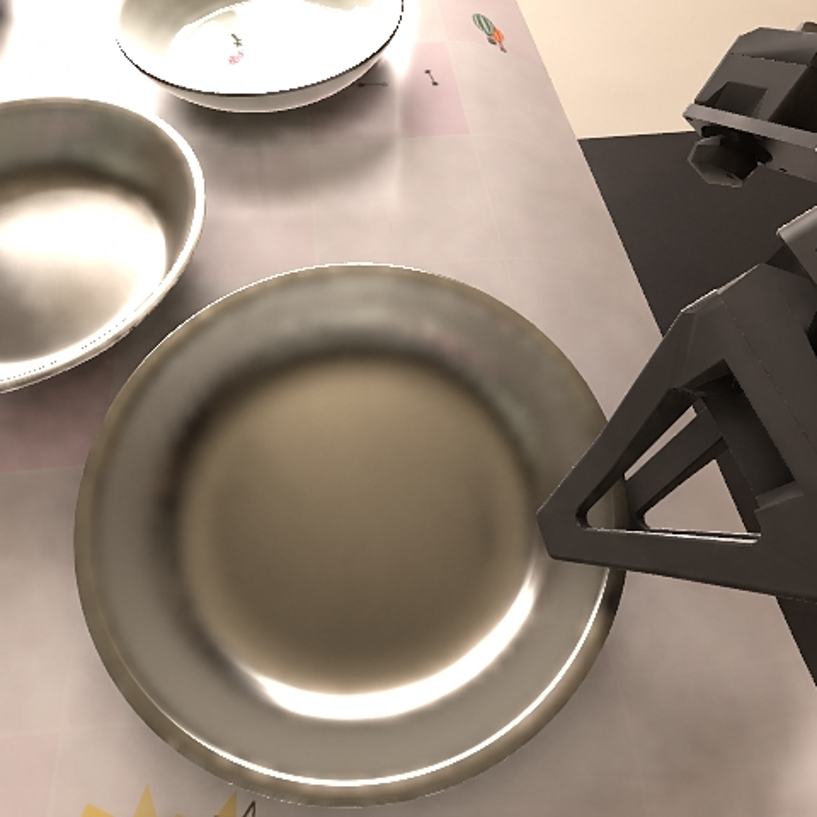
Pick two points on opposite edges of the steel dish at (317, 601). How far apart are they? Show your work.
Physical span ~ 18.7 cm
Edge pixels: (312, 267), (379, 804)
Span in the image = sqrt((379 - 312)**2 + (804 - 267)**2) = 541 px
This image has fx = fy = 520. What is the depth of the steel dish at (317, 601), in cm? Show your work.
Distance = focal length * physical span / span in the image = 520 * 18.7 / 541 = 18.0 cm
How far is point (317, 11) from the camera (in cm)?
36.2
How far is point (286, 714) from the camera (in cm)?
17.1
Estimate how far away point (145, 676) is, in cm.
15.9
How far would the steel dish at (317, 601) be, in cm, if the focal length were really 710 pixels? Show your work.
Distance = focal length * physical span / span in the image = 710 * 18.7 / 541 = 24.5 cm
